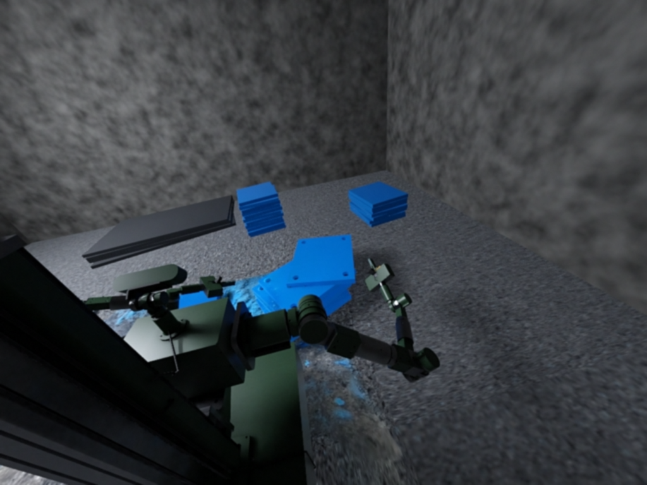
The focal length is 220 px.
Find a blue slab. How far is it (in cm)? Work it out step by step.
Position in the image: (326, 257)
Edge pixels: (292, 264), (353, 258)
Size in the image = √((353 - 292)² + (264 - 258)²) = 61 px
True size ≈ 41.3 cm
Depth = focal length · true size / size in the image = 220 · 41.3 / 61 = 149.0 cm
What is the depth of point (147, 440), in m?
0.400
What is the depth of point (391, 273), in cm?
109.2
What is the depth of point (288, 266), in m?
1.536
